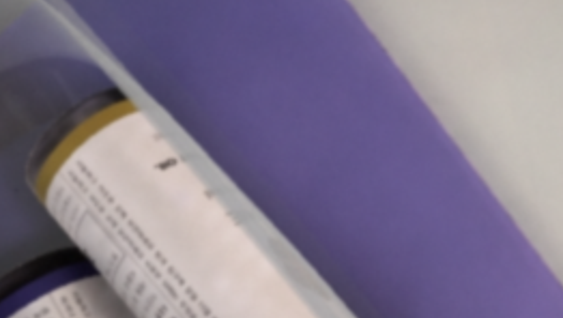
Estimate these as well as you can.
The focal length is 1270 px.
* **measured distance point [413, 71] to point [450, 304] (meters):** 0.04
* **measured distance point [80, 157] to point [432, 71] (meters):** 0.06
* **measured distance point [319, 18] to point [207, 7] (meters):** 0.02
